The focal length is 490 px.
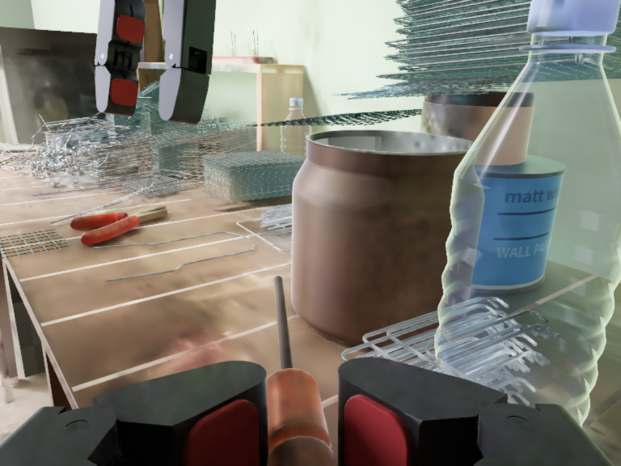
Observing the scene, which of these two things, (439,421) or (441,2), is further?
(441,2)

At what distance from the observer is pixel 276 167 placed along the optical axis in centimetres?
71.5

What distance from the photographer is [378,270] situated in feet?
1.03

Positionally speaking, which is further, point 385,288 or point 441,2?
point 441,2

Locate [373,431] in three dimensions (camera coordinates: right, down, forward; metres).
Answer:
(0.020, 0.064, 0.158)

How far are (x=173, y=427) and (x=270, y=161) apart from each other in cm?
59.3

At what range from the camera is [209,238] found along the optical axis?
21.50 inches

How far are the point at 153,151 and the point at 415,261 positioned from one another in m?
0.64

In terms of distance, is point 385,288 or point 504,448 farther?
point 385,288

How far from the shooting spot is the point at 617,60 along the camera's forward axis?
12.99 inches

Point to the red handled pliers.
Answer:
(123, 219)

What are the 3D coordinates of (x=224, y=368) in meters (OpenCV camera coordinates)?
(-0.032, 0.050, 0.181)

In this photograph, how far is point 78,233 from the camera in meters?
0.55

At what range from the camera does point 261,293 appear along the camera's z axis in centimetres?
41.5

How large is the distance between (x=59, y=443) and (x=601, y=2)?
0.21 metres

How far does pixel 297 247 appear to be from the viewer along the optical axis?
0.35m

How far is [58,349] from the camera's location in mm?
324

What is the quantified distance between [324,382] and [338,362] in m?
0.02
